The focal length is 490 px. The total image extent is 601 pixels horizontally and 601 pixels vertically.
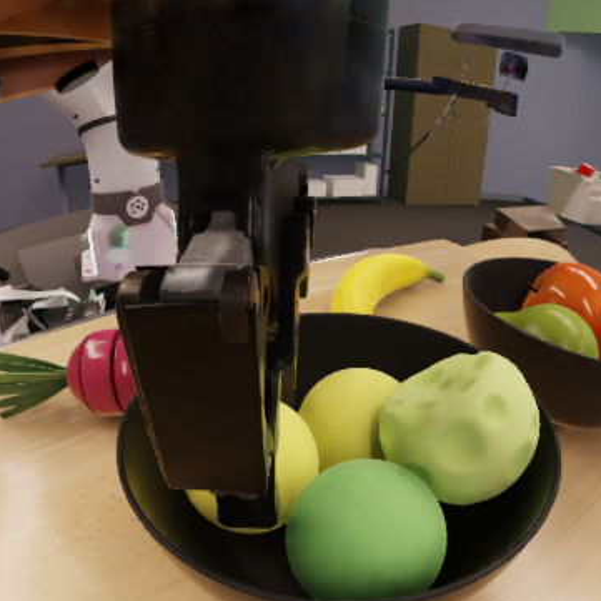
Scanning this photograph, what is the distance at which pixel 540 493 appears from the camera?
14.9 cm

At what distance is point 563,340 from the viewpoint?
248 mm

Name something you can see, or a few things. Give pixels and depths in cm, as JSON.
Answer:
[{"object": "yellow banana", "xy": [358, 283], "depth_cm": 37.7}, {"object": "pale green ball", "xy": [465, 451], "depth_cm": 15.4}, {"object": "red onion", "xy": [40, 378], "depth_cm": 26.0}]

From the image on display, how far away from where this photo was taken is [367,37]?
104mm

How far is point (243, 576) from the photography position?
0.171m

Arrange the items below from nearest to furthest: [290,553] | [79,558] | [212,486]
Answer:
[212,486], [290,553], [79,558]

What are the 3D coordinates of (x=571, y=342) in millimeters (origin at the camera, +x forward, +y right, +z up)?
(247, 154, -19)

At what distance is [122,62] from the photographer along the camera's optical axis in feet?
0.344

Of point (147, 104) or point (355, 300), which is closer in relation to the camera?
point (147, 104)

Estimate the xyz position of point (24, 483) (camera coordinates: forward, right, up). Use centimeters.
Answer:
(22.4, -15.5, -9.2)

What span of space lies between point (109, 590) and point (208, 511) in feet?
0.199

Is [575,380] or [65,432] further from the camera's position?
[65,432]

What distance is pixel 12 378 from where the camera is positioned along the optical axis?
24.9 centimetres

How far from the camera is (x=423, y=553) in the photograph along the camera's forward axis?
13.6cm

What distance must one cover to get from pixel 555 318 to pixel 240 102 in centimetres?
23.1

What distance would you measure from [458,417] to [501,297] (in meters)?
0.239

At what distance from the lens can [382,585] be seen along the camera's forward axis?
13.0 centimetres

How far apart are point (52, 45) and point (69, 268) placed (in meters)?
0.877
